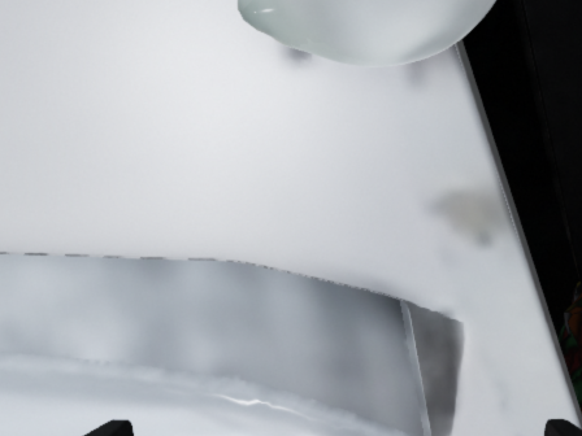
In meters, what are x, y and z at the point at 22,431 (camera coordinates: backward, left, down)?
(-0.202, 0.067, 0.054)

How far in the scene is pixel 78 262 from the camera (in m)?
0.196

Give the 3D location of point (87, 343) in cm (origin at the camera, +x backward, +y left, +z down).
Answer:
(-18.6, 4.6, 2.9)

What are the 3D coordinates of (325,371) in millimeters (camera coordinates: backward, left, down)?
(-182, -8, 36)

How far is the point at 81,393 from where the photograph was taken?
0.614 feet

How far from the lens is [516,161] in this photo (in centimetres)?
100.0

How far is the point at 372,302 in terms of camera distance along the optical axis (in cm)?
19.2

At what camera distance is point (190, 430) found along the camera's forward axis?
0.630ft

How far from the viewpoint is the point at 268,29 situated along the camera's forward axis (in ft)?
0.422

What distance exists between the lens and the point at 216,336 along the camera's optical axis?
0.604ft

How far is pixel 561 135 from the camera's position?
0.702m

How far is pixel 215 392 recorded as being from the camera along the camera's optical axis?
0.591ft
